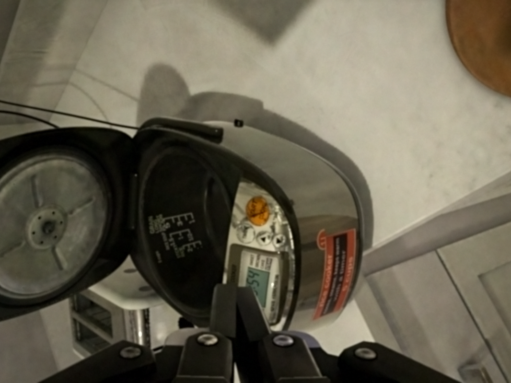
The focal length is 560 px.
How far should the end effector advance along its axis to be level with point (509, 58)? Give it in centimeters.
about 34.4 cm
Is point (269, 219) positioned less than 20 cm from the arm's fingertips?
no
Say the move that gets the fingers lined up with point (509, 58). Give it in centimeters.
25.7 cm right, 8.4 cm up
